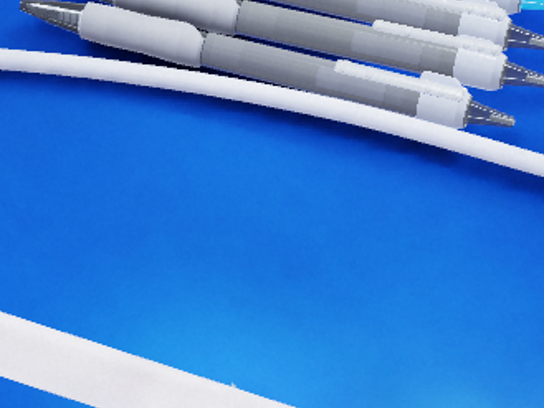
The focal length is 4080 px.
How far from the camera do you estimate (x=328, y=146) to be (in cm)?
114.9

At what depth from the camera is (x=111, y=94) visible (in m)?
1.16

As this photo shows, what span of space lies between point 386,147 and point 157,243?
0.07m

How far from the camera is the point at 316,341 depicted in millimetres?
1117

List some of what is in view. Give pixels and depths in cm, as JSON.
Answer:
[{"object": "long white cable", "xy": [386, 121], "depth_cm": 114.2}]

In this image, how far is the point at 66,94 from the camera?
3.805 feet

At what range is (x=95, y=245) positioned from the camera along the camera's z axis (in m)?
1.13

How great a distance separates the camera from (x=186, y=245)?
44.63 inches

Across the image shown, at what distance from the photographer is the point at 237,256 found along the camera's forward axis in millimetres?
1131

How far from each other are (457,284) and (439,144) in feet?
0.14

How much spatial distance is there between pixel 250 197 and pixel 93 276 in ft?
0.16

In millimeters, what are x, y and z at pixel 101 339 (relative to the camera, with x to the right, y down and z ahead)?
(-47, 37, 1119)

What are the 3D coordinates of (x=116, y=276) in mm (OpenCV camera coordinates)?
(-43, 20, 1129)

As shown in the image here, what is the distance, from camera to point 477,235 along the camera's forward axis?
1133mm
